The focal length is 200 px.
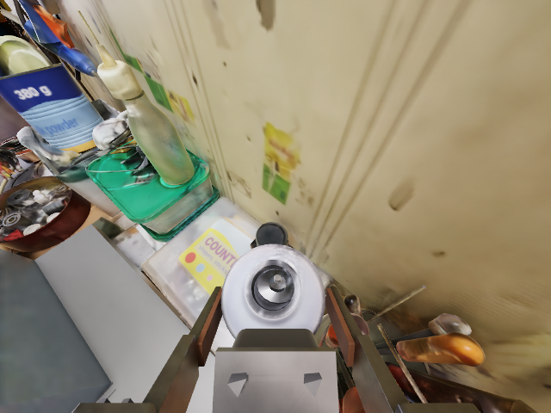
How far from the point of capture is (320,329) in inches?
9.72

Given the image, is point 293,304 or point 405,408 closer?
point 405,408

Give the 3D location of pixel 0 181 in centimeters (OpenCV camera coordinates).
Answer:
(-92.9, -8.6, 66.9)

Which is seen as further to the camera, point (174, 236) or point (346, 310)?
point (174, 236)

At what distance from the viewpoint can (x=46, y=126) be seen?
1.153 feet

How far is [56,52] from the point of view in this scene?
373mm

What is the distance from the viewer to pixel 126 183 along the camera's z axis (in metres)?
0.330

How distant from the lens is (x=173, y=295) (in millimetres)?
301

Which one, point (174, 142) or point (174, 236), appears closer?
point (174, 142)

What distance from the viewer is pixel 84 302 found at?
31.1 cm

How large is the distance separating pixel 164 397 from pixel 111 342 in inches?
12.04

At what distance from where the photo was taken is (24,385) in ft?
0.586

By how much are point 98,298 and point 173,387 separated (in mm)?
346

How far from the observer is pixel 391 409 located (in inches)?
2.72

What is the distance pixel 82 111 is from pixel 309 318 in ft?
1.714

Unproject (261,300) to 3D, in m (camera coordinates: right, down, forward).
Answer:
(-0.009, 0.057, 0.120)

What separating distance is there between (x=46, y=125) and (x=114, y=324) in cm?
36.4

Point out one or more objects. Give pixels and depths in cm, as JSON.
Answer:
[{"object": "screwdriver", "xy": [431, 349], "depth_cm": 17.5}, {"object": "blue tin", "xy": [59, 101], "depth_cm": 34.4}, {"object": "squeeze bottle", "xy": [172, 151], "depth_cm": 27.7}]
